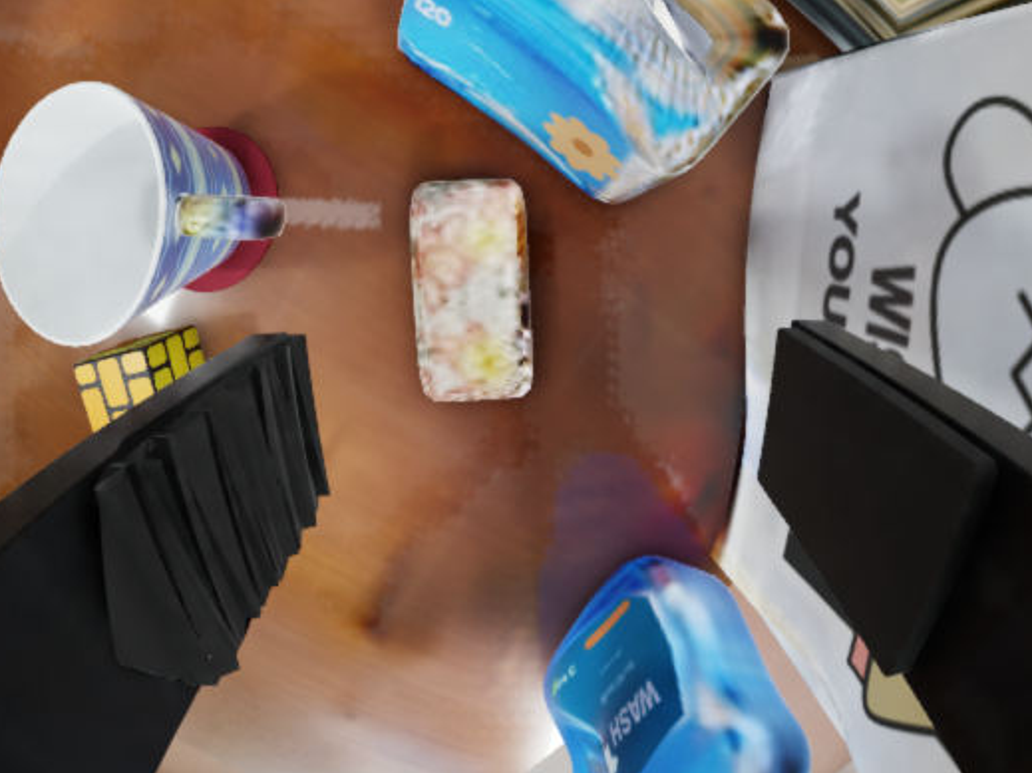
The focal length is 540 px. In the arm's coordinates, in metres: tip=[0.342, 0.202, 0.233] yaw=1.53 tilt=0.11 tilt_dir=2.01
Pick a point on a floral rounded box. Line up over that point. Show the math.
Floral rounded box: pixel (466, 348)
Going straight down, the gripper lands at: (503, 282)
Offset right in the image ≈ -0.019 m
Offset up in the image ≈ -0.030 m
Image right, in the arm's axes = (cos(yaw), sin(yaw)) = (cos(1.53), sin(1.53)) = (0.041, 0.999)
Image up, in the arm's axes = (-sin(yaw), cos(yaw)) = (-0.999, 0.041)
Move = offset right × image right + offset up × image up = -0.019 × (0.041, 0.999) + (-0.030) × (-0.999, 0.041) = (0.029, -0.020) m
Target = tip + move = (0.342, 0.202) + (0.029, -0.020) = (0.371, 0.182) m
Distance to move = √(0.029² + (-0.020)²) = 0.035 m
Lined up before moving (within 0.02 m)? 0.035 ≥ 0.02, so no
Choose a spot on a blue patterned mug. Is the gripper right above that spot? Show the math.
Blue patterned mug: pixel (82, 187)
Going straight down, the gripper lands at: (503, 282)
Offset right in the image ≈ -0.193 m
Offset up in the image ≈ 0.066 m
Image right, in the arm's axes = (cos(yaw), sin(yaw)) = (cos(1.53), sin(1.53)) = (0.041, 0.999)
Image up, in the arm's axes = (-sin(yaw), cos(yaw)) = (-0.999, 0.041)
Move = offset right × image right + offset up × image up = -0.193 × (0.041, 0.999) + 0.066 × (-0.999, 0.041) = (-0.074, -0.190) m
Target = tip + move = (0.342, 0.202) + (-0.074, -0.190) = (0.268, 0.012) m
Distance to move = √((-0.074)² + (-0.190)²) = 0.204 m
Lined up (within 0.02 m)? 0.204 ≥ 0.02, so no
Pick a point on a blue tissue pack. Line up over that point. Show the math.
Blue tissue pack: pixel (484, 18)
Going straight down, the gripper lands at: (503, 282)
Offset right in the image ≈ -0.006 m
Offset up in the image ≈ 0.106 m
Image right, in the arm's axes = (cos(yaw), sin(yaw)) = (cos(1.53), sin(1.53)) = (0.041, 0.999)
Image up, in the arm's axes = (-sin(yaw), cos(yaw)) = (-0.999, 0.041)
Move = offset right × image right + offset up × image up = -0.006 × (0.041, 0.999) + 0.106 × (-0.999, 0.041) = (-0.106, -0.002) m
Target = tip + move = (0.342, 0.202) + (-0.106, -0.002) = (0.236, 0.200) m
Distance to move = √((-0.106)² + (-0.002)²) = 0.106 m
Lined up before moving (within 0.02 m)? 0.106 ≥ 0.02, so no
